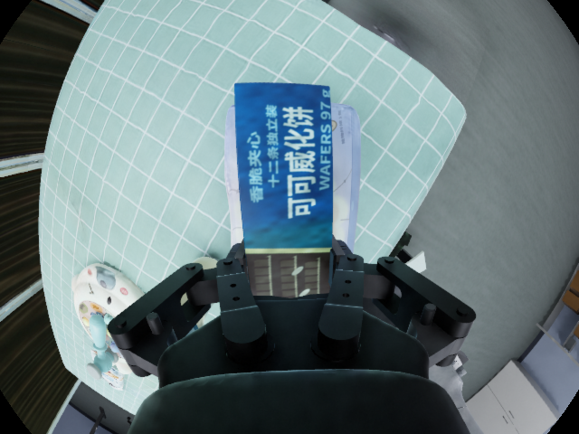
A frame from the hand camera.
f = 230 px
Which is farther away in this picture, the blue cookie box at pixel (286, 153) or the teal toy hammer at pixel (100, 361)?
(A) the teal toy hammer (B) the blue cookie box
A
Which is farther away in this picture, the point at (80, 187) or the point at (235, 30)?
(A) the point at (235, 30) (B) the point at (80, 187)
B
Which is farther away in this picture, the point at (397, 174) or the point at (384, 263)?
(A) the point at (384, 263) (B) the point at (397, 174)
B
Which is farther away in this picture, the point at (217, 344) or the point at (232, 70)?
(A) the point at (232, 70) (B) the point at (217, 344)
A
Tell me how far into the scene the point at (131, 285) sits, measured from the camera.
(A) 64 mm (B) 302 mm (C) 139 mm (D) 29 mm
B
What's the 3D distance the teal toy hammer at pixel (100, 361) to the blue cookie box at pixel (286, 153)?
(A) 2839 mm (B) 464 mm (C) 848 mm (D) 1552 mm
B
